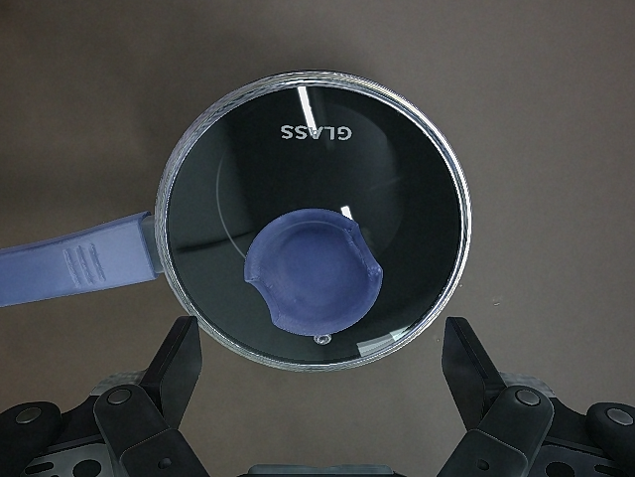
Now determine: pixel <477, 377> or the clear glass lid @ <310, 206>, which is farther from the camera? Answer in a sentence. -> Of pixel <477, 377> and the clear glass lid @ <310, 206>, the one with the larger depth is the clear glass lid @ <310, 206>.
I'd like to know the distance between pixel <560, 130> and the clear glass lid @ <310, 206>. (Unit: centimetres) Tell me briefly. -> Straight-line distance, pixel <560, 130> to the clear glass lid @ <310, 206>: 20.4 cm.
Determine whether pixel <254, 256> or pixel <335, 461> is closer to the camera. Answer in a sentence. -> Of pixel <254, 256> and pixel <335, 461>, the lower depth value goes to pixel <254, 256>.
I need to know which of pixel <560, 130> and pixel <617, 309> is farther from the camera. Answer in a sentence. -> Of pixel <560, 130> and pixel <617, 309>, the more remote from the camera is pixel <617, 309>.
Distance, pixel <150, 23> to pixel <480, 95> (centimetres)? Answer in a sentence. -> The estimated distance from pixel <480, 95> to pixel <150, 23> is 22.4 cm.
